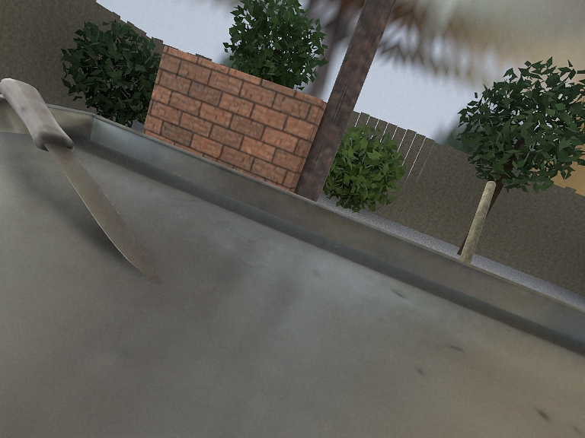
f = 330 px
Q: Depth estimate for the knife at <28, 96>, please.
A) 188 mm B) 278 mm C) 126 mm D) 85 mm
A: A
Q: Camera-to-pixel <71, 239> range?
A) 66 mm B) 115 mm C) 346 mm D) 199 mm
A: B
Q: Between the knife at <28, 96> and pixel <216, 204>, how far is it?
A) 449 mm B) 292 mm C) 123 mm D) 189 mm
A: C
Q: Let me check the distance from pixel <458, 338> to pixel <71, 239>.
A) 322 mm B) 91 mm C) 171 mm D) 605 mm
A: C
